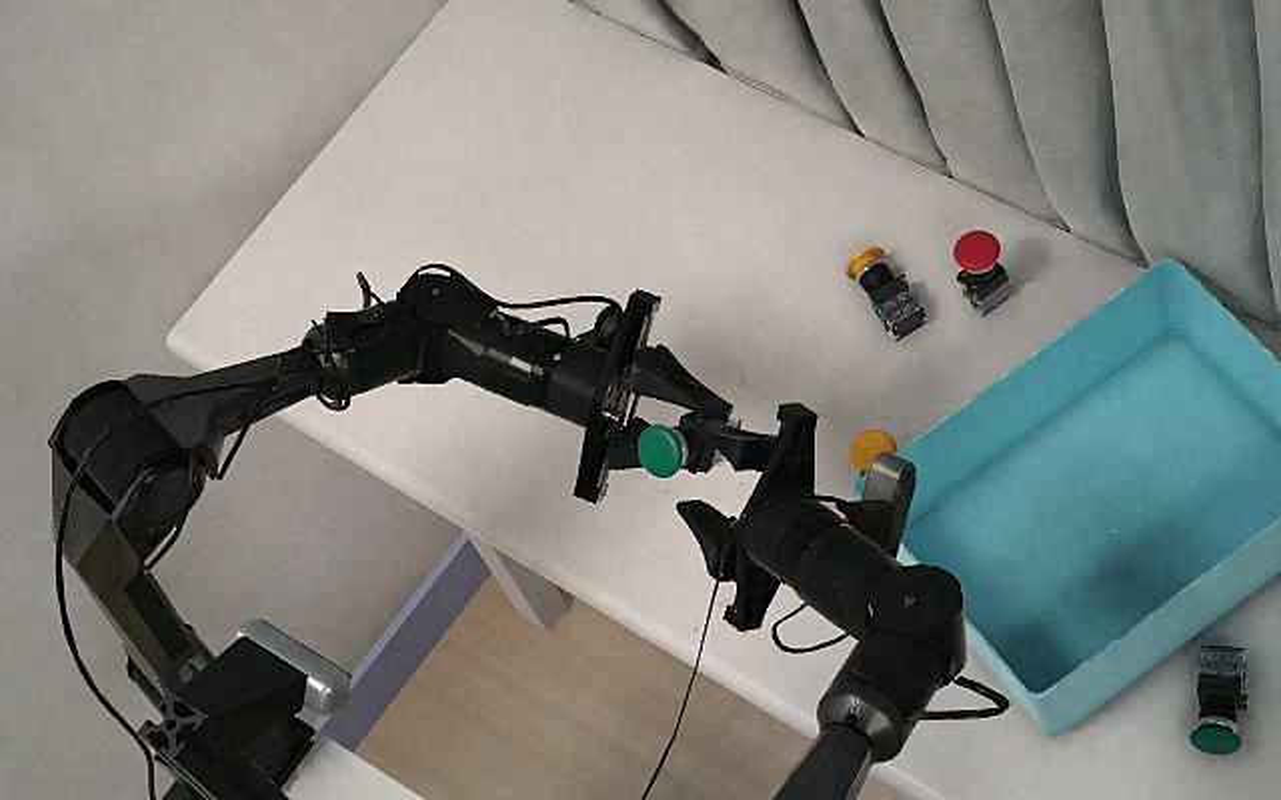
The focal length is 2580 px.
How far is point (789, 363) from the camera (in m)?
2.17
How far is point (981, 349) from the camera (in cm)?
212.8
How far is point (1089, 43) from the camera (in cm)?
186.4
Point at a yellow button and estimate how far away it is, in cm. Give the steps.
Location: (907, 317)
Edge pixels: (859, 252), (914, 330)
Size in pixels = √((914 - 859)² + (330 - 252)²) = 95 px
Actual size ≈ 8.1 cm
Distance from the camera = focal length · actual size / size in pixels = 2580 · 8.1 / 95 = 220.0 cm
